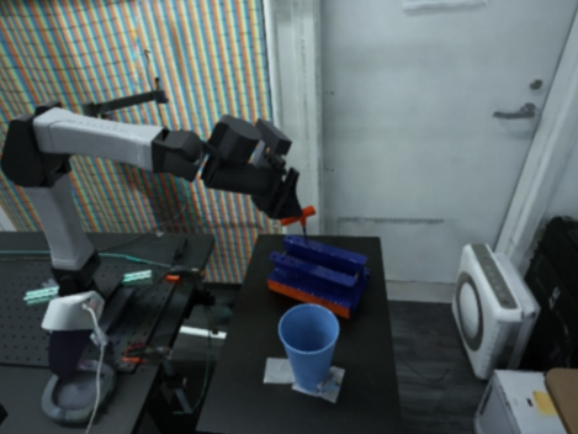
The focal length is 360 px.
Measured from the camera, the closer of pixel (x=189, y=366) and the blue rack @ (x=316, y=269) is the blue rack @ (x=316, y=269).
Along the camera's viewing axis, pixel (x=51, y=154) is 0.60 meters out.
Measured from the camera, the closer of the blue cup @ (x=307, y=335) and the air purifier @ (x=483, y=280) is the blue cup.
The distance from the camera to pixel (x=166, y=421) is 1.20 meters.
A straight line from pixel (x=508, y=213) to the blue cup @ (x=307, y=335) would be 1.51 meters long.
